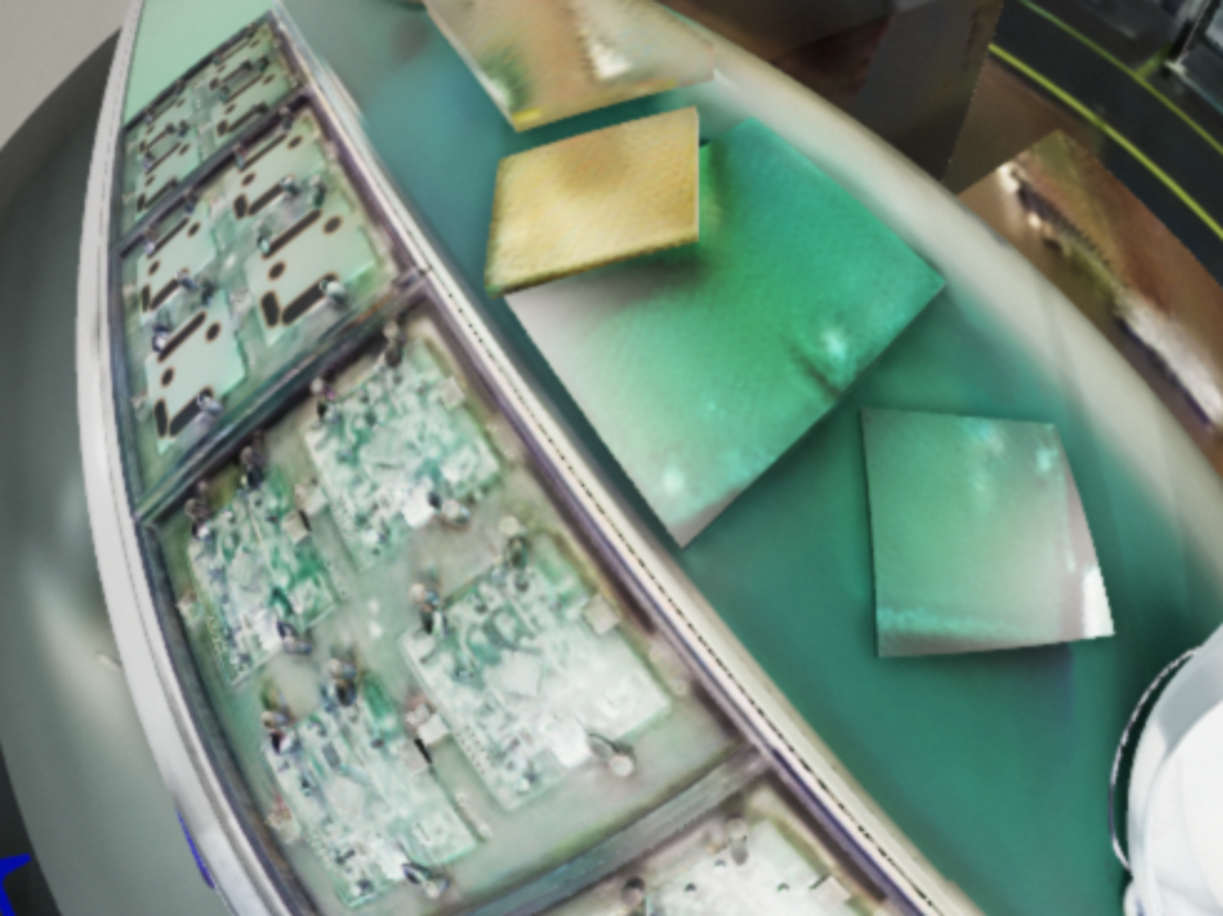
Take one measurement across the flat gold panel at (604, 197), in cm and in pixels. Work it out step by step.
Physical size ≈ 12.2 cm
Edges: (489, 230), (698, 171)
Size in the image = √((698 − 489)² + (230 − 171)²) = 217 px
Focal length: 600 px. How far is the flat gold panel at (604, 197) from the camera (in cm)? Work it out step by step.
Distance = focal length × physical size / size in the image = 600 × 12.2 / 217 = 33.7 cm
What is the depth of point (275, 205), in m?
0.406
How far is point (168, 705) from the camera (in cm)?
24.8
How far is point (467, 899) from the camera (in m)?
0.208
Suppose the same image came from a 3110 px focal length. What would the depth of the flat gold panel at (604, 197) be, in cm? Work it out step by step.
Distance = focal length × physical size / size in the image = 3110 × 12.2 / 217 = 174.8 cm
